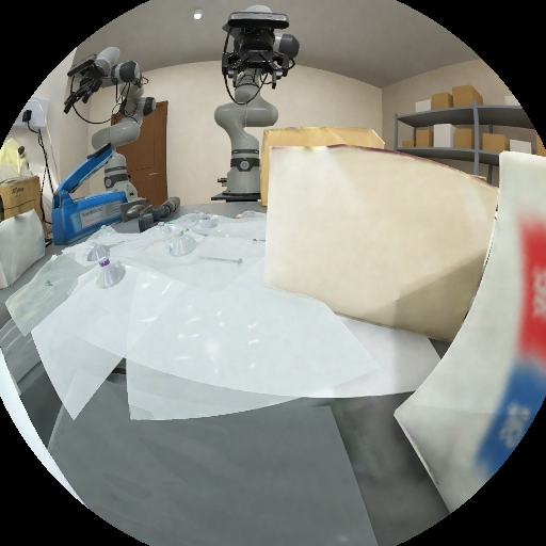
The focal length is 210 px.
Which of the blue heat sealer near [85, 215] and the clear bag near [80, 368] is at the greater distance from the camera?
Answer: The blue heat sealer.
Please report the distance between the lens and pixel [271, 251].
Answer: About 0.125 metres.
Is it pixel [474, 181] or pixel [465, 371] that's closer to the camera?
Answer: Pixel [465, 371].
How far is the clear bag near [80, 368] from the carton near [381, 256]?
Answer: About 0.157 metres.
